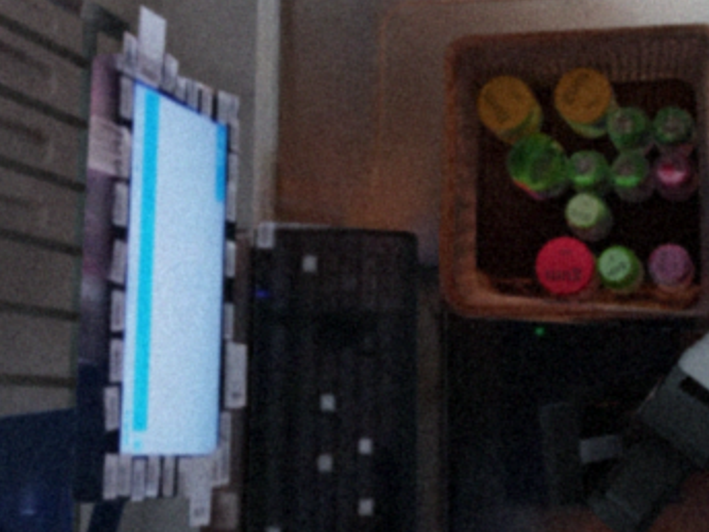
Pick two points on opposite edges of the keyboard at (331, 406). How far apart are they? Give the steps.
True span ≈ 16.5 cm
Opposite edges: (251, 405), (418, 408)
Span in pixels = √((418 − 251)² + (408 − 405)²) = 167 px
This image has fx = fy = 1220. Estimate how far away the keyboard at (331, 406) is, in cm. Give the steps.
Depth = focal length × true span / span in pixels = 1220 × 16.5 / 167 = 120.5 cm
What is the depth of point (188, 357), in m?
1.034
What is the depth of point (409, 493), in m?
1.208
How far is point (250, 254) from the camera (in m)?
1.240
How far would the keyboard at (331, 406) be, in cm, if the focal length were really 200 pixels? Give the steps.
Depth = focal length × true span / span in pixels = 200 × 16.5 / 167 = 19.8 cm
